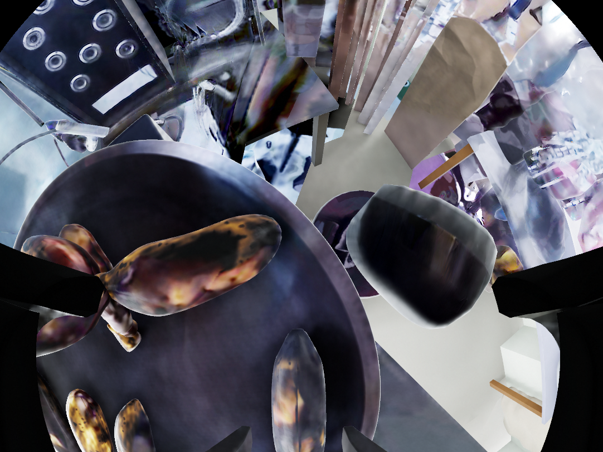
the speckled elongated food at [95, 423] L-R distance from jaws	5.3 inches to the left
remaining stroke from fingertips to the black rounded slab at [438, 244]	7.6 inches
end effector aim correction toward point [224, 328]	1.5 inches to the left, then 1.8 inches up
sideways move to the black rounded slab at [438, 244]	7.2 inches to the right
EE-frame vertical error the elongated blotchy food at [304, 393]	0.8 inches up
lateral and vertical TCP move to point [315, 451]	0.4 inches to the right, then 0.7 inches down
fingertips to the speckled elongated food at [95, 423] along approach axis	0.4 inches
